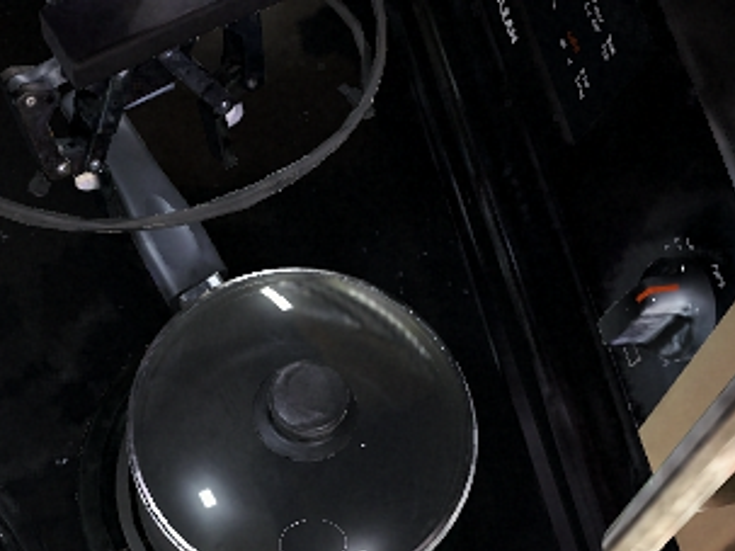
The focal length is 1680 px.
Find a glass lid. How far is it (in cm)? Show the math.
Location: (335, 389)
Edges: (126, 430), (475, 430)
Size in pixels = 475 - 126 = 349 px
Physical size ~ 19.1 cm
Distance = focal length * physical size / size in pixels = 1680 * 19.1 / 349 = 91.9 cm
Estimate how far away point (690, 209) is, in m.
0.82
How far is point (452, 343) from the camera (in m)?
1.06
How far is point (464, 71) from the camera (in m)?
1.09
